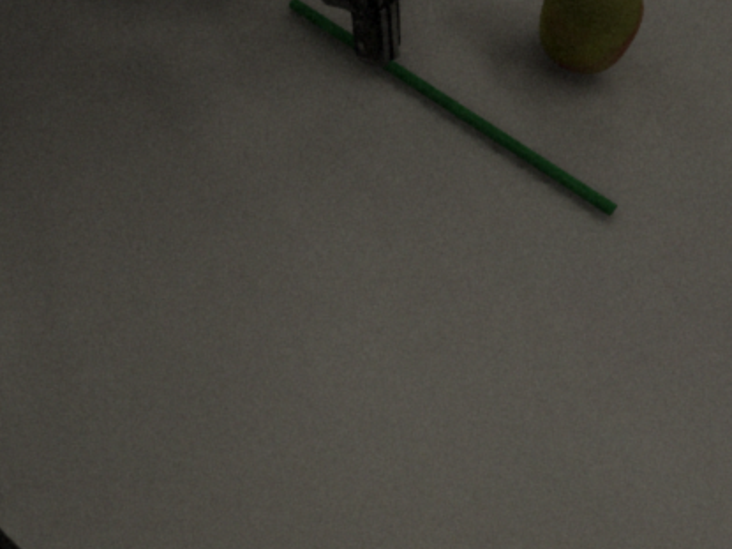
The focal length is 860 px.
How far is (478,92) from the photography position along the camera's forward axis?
55.2cm

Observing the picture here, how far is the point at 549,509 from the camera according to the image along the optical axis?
369 mm

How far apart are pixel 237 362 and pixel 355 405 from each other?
0.06 metres

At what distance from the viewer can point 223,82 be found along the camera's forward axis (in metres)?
0.51

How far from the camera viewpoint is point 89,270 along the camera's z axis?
0.41 meters

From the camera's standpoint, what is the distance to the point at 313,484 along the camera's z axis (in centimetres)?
36.0

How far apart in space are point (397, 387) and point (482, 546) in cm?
8.2

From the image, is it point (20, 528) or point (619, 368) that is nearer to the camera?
point (20, 528)

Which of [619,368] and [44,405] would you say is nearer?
[44,405]

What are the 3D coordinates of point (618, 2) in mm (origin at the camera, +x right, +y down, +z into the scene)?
(163, -175, 536)

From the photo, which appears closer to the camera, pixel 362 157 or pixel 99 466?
pixel 99 466

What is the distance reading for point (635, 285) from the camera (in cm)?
46.6

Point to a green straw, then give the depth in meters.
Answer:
(609, 205), 0.493 meters

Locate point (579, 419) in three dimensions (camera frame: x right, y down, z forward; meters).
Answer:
(0.102, 0.069, 0.402)

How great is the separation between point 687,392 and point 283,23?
339 mm

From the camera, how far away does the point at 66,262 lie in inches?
16.18

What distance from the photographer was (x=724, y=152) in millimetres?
561
